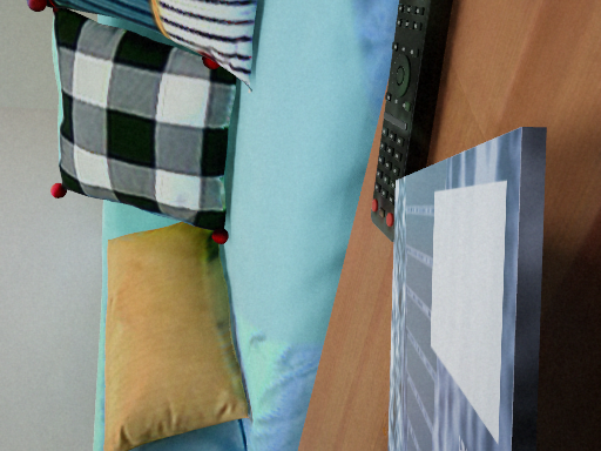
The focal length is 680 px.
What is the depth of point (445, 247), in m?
0.175
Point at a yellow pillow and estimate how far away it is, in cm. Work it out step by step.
Position in the image: (191, 383)
Edges: (105, 344), (231, 323)
Size in pixels = √((231 − 105)² + (344 − 323)²) = 128 px
Physical size ≈ 22.8 cm
Depth = focal length × physical size ÷ size in pixels = 680 × 22.8 ÷ 128 = 121.1 cm
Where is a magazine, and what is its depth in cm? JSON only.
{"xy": [457, 352], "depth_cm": 15.5}
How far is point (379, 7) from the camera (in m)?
0.650
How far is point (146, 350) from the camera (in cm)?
117.5
